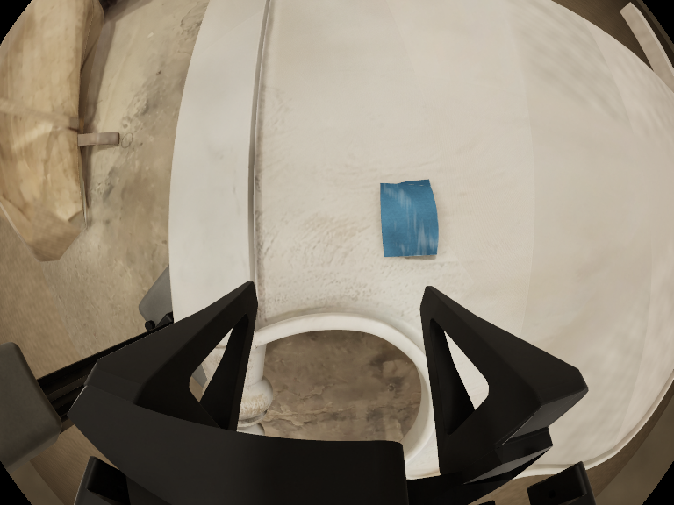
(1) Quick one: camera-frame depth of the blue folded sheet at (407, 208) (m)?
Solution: 0.248 m from the camera.
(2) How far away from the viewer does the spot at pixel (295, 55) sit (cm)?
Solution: Looks like 26.1 cm.
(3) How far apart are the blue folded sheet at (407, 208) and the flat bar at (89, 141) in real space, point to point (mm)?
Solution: My estimate is 1723 mm.
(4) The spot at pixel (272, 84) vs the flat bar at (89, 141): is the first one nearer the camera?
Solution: yep
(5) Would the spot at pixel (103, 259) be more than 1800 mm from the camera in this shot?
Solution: nope
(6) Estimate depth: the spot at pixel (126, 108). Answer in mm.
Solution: About 1086 mm from the camera.
